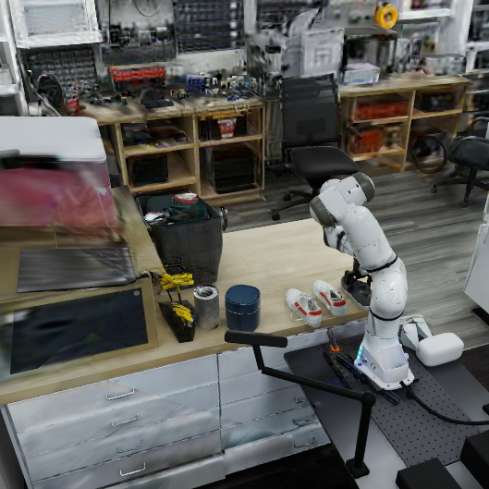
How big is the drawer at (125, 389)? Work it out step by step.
Real size ~ 75.0 cm
Opposite edges: (12, 418), (217, 367)
Apparent size = sqrt((217 - 12)**2 + (418 - 367)**2) = 211 px
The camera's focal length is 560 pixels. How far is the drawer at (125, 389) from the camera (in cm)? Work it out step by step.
Distance = focal length * real size / apparent size = 560 * 75.0 / 211 = 199.1 cm
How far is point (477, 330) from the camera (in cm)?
356.3
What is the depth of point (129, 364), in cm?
203.3
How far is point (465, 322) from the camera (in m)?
3.63
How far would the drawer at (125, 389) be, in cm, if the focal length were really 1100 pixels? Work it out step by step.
Distance = focal length * real size / apparent size = 1100 * 75.0 / 211 = 391.0 cm
